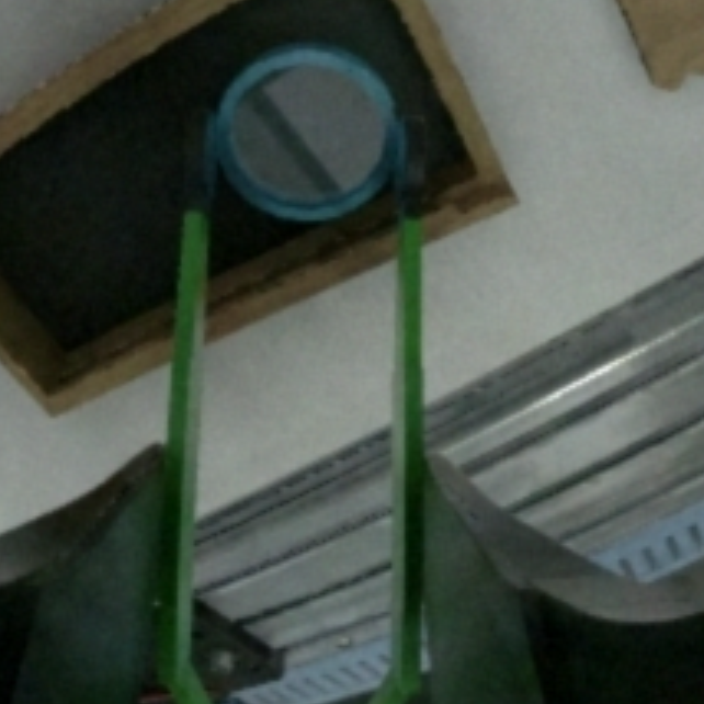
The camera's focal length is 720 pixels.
What is the depth value of the surface at <606, 587>, in inches?
Answer:
2.9 in.
ok so the surface at <90, 202> and the surface at <212, 682>, which one is further away from the camera in this shot
Answer:
The surface at <212, 682>.
How far into the scene is the surface at <347, 231>, counting from the camera, in inches?
Answer:
6.8 in.
